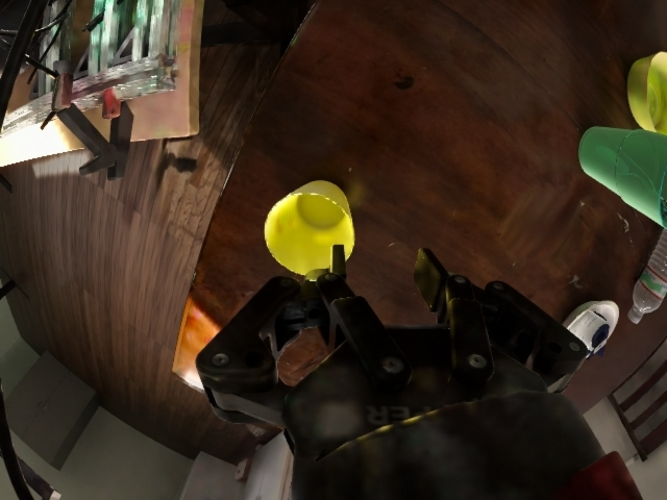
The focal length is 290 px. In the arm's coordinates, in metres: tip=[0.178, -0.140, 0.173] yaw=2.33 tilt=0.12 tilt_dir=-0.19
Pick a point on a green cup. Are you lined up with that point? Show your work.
Green cup: at (636, 154)
Spot straight below the gripper: (373, 189)
Offset right in the image ~ 0.237 m
Offset up in the image ~ 0.102 m
Image right, in the arm's axes = (cos(yaw), sin(yaw)) = (cos(2.33), sin(2.33)) = (-0.688, 0.725)
Image up, in the arm's axes = (-sin(yaw), cos(yaw)) = (-0.725, -0.688)
Move = offset right * image right + offset up * image up = 0.237 * (-0.688, 0.725) + 0.102 * (-0.725, -0.688) = (-0.237, 0.102) m
New position = tip + move = (0.178, -0.140) + (-0.237, 0.102) = (-0.059, -0.038) m
Length of the move = sqrt((-0.237)**2 + 0.102**2) = 0.258 m
Lined up (within 0.02 m)? 0.258 >= 0.02, so no
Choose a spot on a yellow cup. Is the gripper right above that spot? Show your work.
Yellow cup: at (327, 222)
Spot straight below the gripper: (373, 189)
Offset right in the image ~ -0.047 m
Offset up in the image ~ -0.041 m
Image right, in the arm's axes = (cos(yaw), sin(yaw)) = (cos(2.33), sin(2.33)) = (-0.688, 0.725)
Image up, in the arm's axes = (-sin(yaw), cos(yaw)) = (-0.725, -0.688)
Move = offset right * image right + offset up * image up = -0.047 * (-0.688, 0.725) + (-0.041) * (-0.725, -0.688) = (0.062, -0.006) m
New position = tip + move = (0.178, -0.140) + (0.062, -0.006) = (0.240, -0.146) m
Length of the move = sqrt(0.062**2 + (-0.006)**2) = 0.062 m
Lined up (within 0.02 m)? 0.062 >= 0.02, so no
